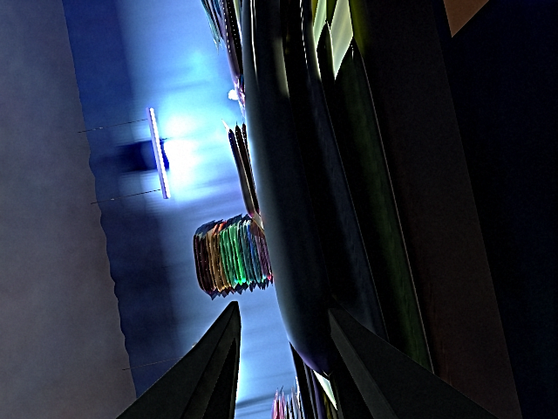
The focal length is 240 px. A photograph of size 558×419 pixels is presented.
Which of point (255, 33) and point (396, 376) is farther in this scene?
point (255, 33)

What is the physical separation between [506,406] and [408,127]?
11.8 centimetres

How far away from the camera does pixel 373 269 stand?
0.361 feet

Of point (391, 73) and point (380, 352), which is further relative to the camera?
point (391, 73)

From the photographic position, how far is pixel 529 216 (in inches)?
12.25

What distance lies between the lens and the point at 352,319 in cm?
7.7

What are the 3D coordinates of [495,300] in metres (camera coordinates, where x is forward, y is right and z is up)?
(0.097, 0.088, -0.037)

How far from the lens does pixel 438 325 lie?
9.6cm

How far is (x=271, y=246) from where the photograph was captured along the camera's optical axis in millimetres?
104

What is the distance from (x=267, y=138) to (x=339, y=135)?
0.124ft

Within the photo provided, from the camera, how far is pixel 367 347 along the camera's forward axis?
0.203 ft

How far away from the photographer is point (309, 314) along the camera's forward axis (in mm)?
90

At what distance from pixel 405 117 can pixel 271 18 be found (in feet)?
0.232

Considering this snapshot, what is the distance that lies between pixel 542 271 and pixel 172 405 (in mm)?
447

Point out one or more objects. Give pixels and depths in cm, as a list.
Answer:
- flat pack (272, 166): 9.7 cm

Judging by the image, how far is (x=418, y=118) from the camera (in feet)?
0.320

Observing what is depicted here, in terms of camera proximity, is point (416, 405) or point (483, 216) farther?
point (483, 216)

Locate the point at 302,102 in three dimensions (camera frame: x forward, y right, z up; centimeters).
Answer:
(11.3, 1.1, 5.1)
